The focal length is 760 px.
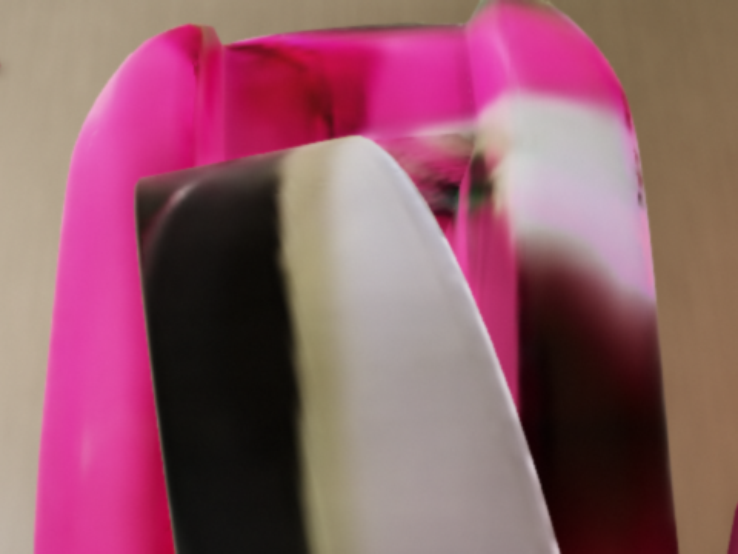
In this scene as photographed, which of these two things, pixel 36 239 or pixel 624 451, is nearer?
pixel 624 451

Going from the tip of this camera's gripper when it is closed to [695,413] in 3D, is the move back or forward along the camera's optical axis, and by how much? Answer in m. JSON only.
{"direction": "forward", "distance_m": 0.067}

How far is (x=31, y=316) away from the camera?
16.8 cm

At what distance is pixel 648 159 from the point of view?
179 mm

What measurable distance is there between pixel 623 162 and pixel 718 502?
0.349 feet

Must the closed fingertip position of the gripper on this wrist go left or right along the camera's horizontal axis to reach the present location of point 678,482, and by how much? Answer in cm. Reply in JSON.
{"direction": "right", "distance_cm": 6.6}

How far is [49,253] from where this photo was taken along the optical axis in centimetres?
17.2

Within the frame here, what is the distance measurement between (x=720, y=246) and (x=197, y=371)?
6.17 inches

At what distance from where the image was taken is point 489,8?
0.091 meters

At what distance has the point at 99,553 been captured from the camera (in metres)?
0.070

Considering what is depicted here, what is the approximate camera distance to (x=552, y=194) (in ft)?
0.252

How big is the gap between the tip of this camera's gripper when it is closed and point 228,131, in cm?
5.9

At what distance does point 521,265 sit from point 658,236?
11.0 cm

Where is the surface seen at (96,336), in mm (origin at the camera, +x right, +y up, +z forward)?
(-27, -6, 73)

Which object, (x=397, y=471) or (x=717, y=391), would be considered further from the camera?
(x=717, y=391)

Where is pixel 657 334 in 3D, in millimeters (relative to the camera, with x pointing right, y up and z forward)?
(29, -6, 77)

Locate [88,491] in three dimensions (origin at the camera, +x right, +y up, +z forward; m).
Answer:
(-0.026, -0.020, 0.071)

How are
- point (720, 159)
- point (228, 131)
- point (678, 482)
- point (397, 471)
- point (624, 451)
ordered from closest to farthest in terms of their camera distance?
1. point (397, 471)
2. point (624, 451)
3. point (228, 131)
4. point (678, 482)
5. point (720, 159)

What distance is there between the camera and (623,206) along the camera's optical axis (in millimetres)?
77

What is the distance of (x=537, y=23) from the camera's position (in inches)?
3.29

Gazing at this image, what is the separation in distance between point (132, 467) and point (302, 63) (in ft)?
0.194

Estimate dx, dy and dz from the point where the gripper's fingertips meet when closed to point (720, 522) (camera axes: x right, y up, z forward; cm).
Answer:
(7.4, -1.3, 6.0)

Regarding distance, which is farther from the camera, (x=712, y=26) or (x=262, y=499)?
(x=712, y=26)

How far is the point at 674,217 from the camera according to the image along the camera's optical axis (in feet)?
0.574

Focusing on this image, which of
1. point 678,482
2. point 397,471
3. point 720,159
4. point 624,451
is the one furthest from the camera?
point 720,159

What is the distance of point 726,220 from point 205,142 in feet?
0.444

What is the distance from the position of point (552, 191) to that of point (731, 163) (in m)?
0.123
